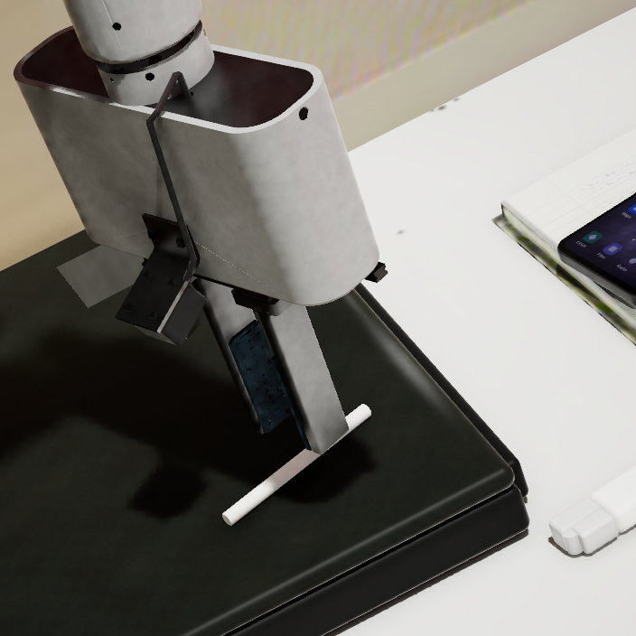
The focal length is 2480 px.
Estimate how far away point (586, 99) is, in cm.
139.4
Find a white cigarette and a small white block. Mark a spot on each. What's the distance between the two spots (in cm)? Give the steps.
White cigarette: at (238, 511), depth ≈ 112.7 cm
Small white block: at (612, 499), depth ≈ 109.8 cm
Offset in the image plane ≈ 16.5 cm
Depth offset = 112.7 − 109.8 = 2.9 cm
Distance = √(offset in the image plane² + depth offset²) = √(16.5² + 2.9²) = 16.8 cm
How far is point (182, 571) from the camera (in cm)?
111.5
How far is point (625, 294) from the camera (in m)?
1.21
